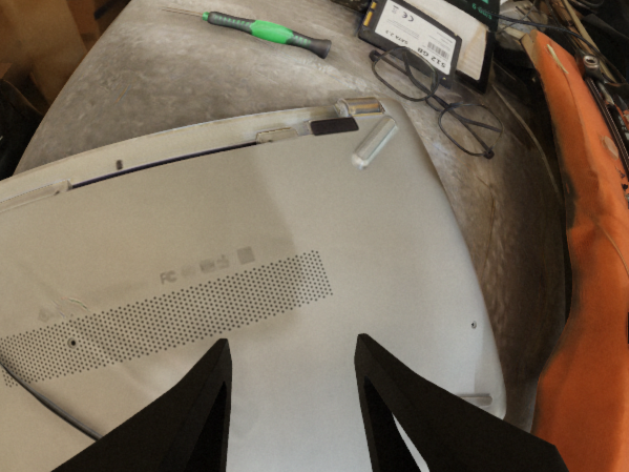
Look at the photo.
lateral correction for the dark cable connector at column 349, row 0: right
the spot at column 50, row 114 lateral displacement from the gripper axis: left by 148 mm
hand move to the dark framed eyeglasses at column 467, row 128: right by 152 mm, then up by 65 mm, then forward by 156 mm
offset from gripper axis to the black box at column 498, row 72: right by 251 mm, then up by 134 mm
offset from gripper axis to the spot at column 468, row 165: right by 148 mm, then up by 36 mm
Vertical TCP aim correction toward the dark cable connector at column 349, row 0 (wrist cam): up
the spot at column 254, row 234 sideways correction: left by 15 mm
